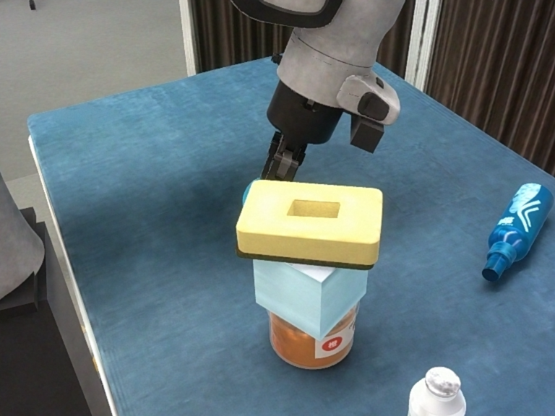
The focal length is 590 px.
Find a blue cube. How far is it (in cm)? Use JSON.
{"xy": [330, 289], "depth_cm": 46.3}
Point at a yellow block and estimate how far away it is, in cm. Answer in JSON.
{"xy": [264, 221], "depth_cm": 46.1}
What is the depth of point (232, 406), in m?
0.519
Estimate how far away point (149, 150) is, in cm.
85.6
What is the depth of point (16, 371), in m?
0.687
